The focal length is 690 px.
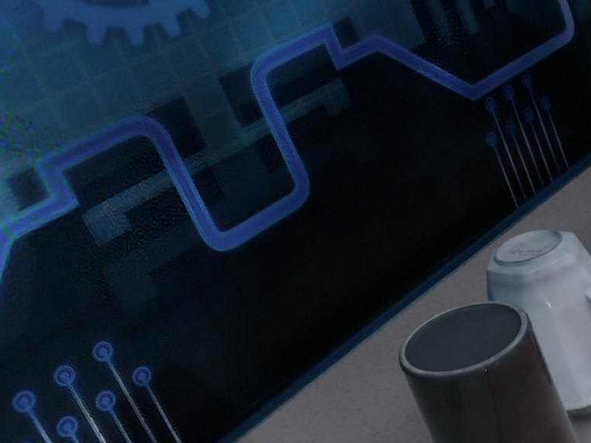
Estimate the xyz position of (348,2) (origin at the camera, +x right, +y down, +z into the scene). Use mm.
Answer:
(57, -233, 732)

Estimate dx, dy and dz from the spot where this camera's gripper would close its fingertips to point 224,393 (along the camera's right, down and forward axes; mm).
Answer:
(-60, 143, 564)

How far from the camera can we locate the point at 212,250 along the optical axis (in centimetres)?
65.0

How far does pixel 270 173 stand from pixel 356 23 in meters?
0.195

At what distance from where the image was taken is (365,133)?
743 millimetres

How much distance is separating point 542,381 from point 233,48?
1.417ft

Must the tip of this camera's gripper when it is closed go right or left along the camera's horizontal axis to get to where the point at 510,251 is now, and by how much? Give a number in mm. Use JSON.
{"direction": "right", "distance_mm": 157}

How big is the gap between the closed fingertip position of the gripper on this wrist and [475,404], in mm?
295

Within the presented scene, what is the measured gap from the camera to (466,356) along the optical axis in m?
0.372

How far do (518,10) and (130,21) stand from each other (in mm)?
503

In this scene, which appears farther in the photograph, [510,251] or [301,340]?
[301,340]

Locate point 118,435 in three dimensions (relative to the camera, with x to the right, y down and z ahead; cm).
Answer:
(-15.5, 18.8, 60.3)

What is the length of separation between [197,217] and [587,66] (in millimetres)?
603

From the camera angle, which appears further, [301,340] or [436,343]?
[301,340]

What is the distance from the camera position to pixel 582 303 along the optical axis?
43.7 cm

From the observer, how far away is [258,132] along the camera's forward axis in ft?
2.219

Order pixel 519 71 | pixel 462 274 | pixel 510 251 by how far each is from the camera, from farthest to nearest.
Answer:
pixel 519 71 > pixel 462 274 > pixel 510 251

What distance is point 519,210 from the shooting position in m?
0.867

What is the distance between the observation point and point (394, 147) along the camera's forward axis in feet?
2.505

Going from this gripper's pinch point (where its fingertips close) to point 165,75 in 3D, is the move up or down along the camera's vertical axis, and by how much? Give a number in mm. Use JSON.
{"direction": "up", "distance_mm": 153}

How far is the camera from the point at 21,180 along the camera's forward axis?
0.563 m

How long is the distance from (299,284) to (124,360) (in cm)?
19.0

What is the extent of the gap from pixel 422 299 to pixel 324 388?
152mm

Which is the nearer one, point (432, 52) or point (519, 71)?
point (432, 52)

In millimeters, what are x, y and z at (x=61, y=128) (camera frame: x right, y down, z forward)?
(-196, -79, 580)

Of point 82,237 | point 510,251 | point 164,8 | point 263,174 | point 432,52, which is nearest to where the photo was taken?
point 510,251

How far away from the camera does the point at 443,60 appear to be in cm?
80.1
